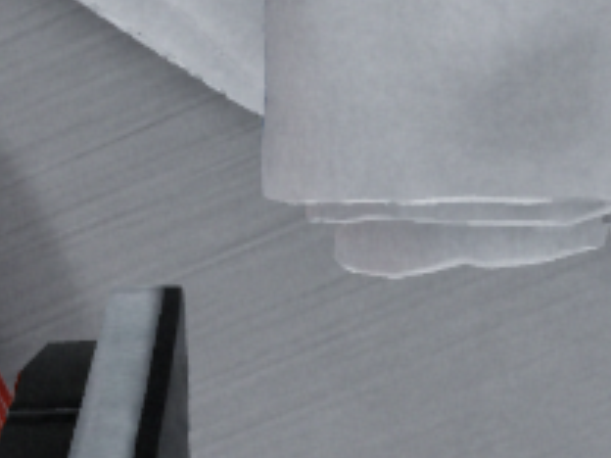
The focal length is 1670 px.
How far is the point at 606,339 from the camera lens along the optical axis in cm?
37.1

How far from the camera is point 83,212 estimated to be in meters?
0.357

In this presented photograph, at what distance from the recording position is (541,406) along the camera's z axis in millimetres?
378

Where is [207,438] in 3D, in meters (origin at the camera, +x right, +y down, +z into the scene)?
(-0.022, 0.047, 0.379)

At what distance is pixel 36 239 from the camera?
0.360m

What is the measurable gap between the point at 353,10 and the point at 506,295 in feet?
0.444

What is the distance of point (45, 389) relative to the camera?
14.0 cm

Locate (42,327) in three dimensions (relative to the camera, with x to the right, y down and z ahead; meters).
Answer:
(-0.057, 0.021, 0.368)

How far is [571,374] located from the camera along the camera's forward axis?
37.4cm

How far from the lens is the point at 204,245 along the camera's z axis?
36.1 centimetres

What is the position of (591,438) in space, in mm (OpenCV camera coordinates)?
(65, 47, 381)

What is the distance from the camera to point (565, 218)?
0.237 m

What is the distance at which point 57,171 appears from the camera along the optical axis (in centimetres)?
35.4
